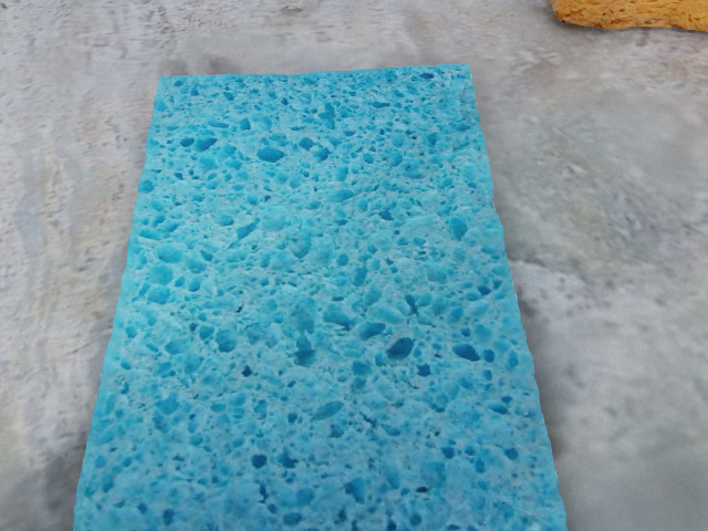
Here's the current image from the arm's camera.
Operator: Are the camera and the surface at x=374, y=226 separated by more than 200 mm? Format: JSON
Robot: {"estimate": false}
Operator: Is the surface at x=112, y=481 at less than 56 mm from the camera? Format: JSON
Robot: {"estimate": false}
Operator: Estimate how far from the lens the surface at x=608, y=519 is. [millimetres] Format: JSON
Robot: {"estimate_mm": 125}
Operator: Give me the depth of the surface at x=533, y=305. [millimetres] Format: JSON
Robot: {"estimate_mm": 152}
Operator: How far would I have to move to get from the surface at x=374, y=226 to the surface at x=112, y=481 in a straight line, in millimetres? Format: JSON
Robot: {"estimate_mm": 67}
